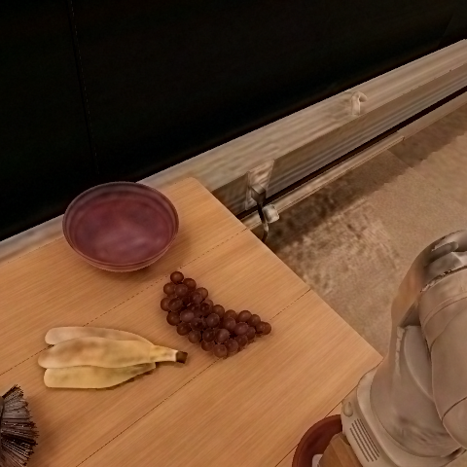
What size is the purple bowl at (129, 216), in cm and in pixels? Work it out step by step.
Physical size ≈ 15.5 cm
Edges: (62, 226), (179, 226)
Size in pixels = 179 - 62 = 117 px
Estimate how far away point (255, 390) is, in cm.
63.2
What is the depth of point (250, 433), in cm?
59.7
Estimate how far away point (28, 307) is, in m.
0.641
